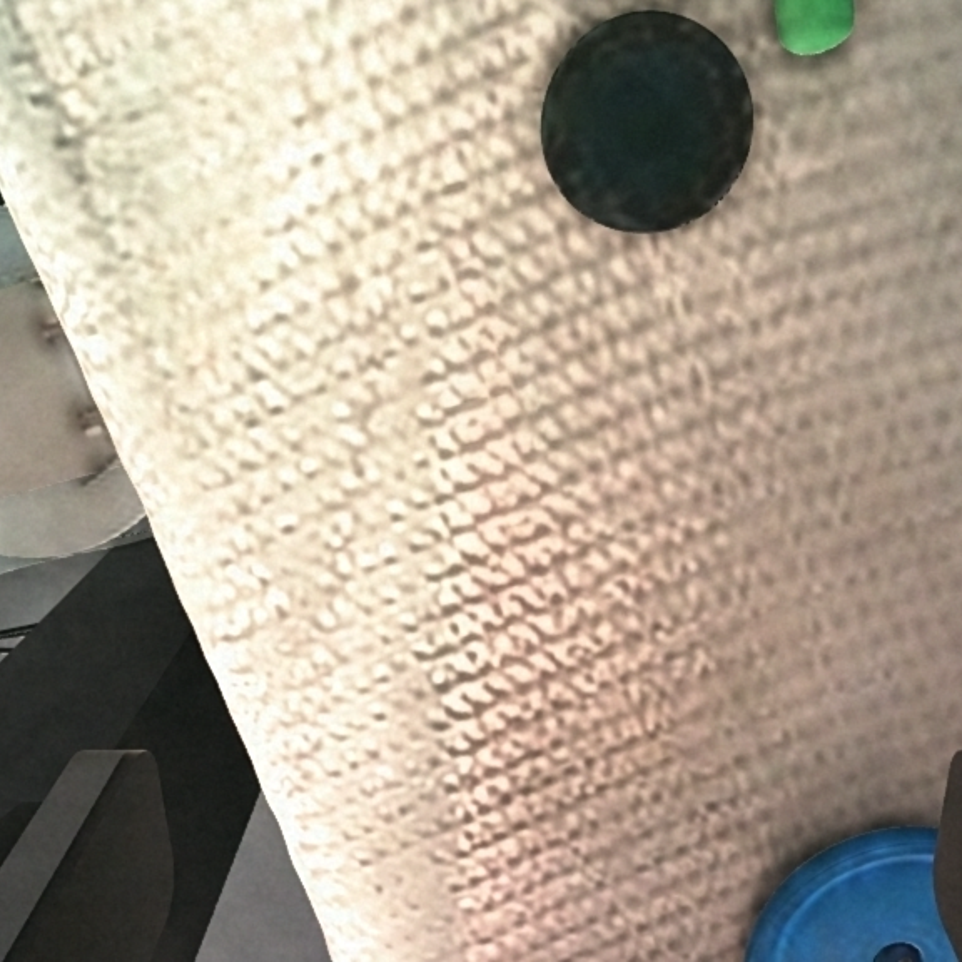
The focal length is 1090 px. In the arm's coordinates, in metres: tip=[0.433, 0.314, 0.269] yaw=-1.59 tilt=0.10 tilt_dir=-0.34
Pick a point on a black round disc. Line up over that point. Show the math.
Black round disc: at (638, 169)
Spot straight below the gripper: (527, 387)
Gap right in the image ≈ 0.032 m
Gap up in the image ≈ 0.064 m
Image right, in the arm's axes = (cos(yaw), sin(yaw)) = (cos(-1.59), sin(-1.59)) = (-0.019, -1.000)
Image up, in the arm's axes = (-sin(yaw), cos(yaw)) = (1.000, -0.019)
Move = gap right * image right + gap up * image up = 0.032 * (-0.019, -1.000) + 0.064 * (1.000, -0.019) = (0.063, -0.033) m
Goal = tip + move = (0.433, 0.314) + (0.063, -0.033) = (0.496, 0.281) m
Length of the move = sqrt(0.063^2 + (-0.033)^2) = 0.071 m
Lined up to begin with (within 0.02 m)? 0.071 >= 0.02, so no
